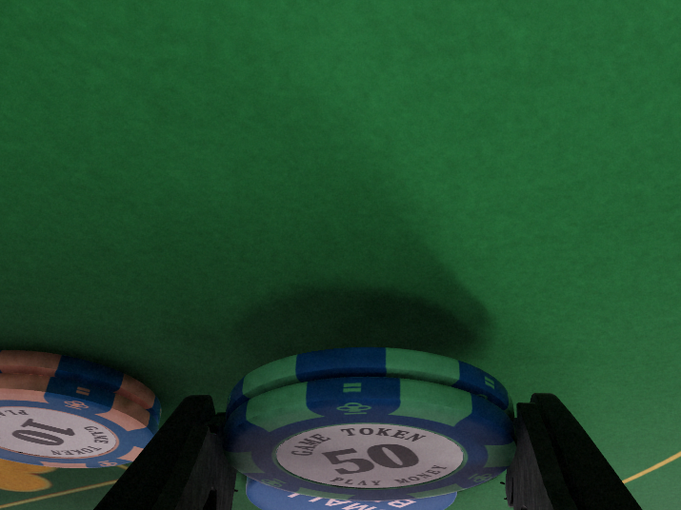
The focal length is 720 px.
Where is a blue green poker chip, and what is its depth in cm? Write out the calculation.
Location: (462, 427)
Edge pixels: (222, 439), (517, 439)
Span in the image = 517 − 222 = 295 px
Physical span ≈ 3.8 cm
Distance from the camera = focal length × physical span ÷ span in the image = 720 × 3.8 ÷ 295 = 9.3 cm
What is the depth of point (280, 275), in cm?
10.2
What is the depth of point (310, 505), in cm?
17.1
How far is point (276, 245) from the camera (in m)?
0.096
